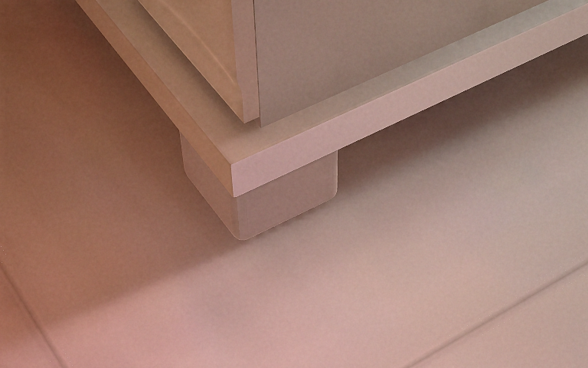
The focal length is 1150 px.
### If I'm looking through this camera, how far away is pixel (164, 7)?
around 84.2 cm

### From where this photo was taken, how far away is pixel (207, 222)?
around 88.1 cm

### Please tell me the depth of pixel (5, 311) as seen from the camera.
around 82.7 cm

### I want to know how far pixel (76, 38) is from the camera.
around 103.3 cm

